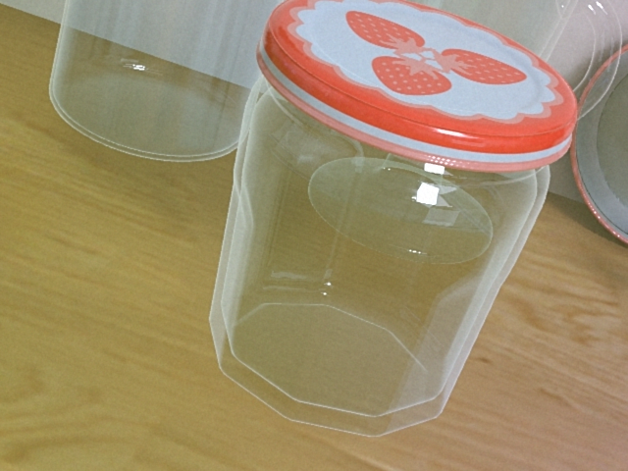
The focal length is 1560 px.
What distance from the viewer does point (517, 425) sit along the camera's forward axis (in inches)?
16.99

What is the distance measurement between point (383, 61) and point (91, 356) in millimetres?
108

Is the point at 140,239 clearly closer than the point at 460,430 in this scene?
No

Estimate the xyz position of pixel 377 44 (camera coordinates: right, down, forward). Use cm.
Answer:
(1.6, -4.8, 39.1)

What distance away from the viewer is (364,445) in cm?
40.4

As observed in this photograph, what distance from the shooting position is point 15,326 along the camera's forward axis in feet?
1.346

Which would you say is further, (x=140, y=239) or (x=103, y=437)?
(x=140, y=239)

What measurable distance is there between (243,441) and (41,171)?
136mm

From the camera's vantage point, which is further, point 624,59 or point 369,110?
point 624,59

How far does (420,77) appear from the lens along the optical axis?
0.379 metres

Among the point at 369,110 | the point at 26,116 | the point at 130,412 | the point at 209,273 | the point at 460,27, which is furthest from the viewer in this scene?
the point at 26,116

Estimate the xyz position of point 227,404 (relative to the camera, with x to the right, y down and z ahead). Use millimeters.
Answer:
(-22, 44, 404)

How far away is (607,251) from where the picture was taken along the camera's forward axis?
1.781 ft

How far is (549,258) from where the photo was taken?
1.727 feet

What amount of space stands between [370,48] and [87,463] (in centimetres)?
12.2

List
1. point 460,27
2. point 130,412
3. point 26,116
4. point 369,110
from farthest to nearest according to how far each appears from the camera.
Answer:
point 26,116
point 460,27
point 130,412
point 369,110

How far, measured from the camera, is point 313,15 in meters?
0.395

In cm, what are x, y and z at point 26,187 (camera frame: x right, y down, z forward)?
(-8.7, -1.4, 47.6)

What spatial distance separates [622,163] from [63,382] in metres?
0.239

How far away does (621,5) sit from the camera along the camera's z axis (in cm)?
53.9

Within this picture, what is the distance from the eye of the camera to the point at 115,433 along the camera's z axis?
382 mm

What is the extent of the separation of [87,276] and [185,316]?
0.101 feet
